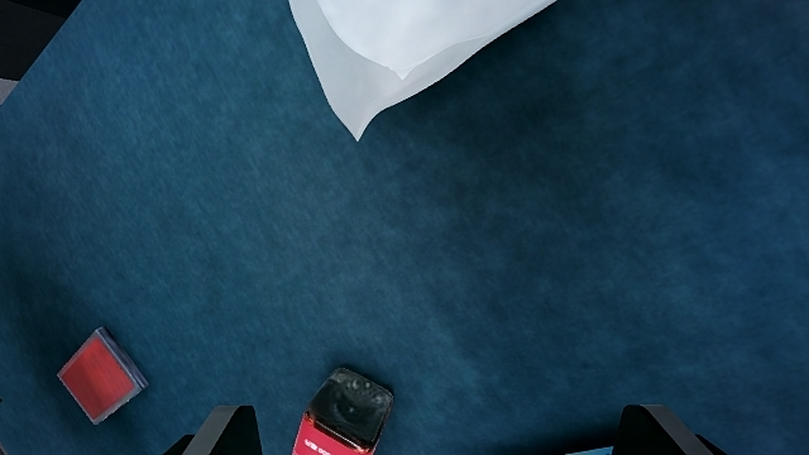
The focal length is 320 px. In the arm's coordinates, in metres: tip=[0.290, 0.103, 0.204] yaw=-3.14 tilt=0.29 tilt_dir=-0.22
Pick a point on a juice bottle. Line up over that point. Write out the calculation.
Juice bottle: at (333, 422)
Going straight down, the gripper lands at: (476, 247)
Offset right in the picture ≈ -0.087 m
Offset up in the picture ≈ -0.119 m
Picture right, in the arm's axes = (cos(yaw), sin(yaw)) = (cos(-3.14), sin(-3.14)) = (-1.000, -0.002)
Picture up, in the arm's axes = (-sin(yaw), cos(yaw)) = (0.002, -1.000)
Move = offset right × picture right + offset up × picture up = -0.087 × (-1.000, -0.002) + (-0.119) × (0.002, -1.000) = (0.087, 0.119) m
Goal = tip + move = (0.290, 0.103) + (0.087, 0.119) = (0.377, 0.222) m
Distance to move = √(0.087² + 0.119²) = 0.147 m
Lined up already (within 0.02 m)? 0.147 ≥ 0.02, so no
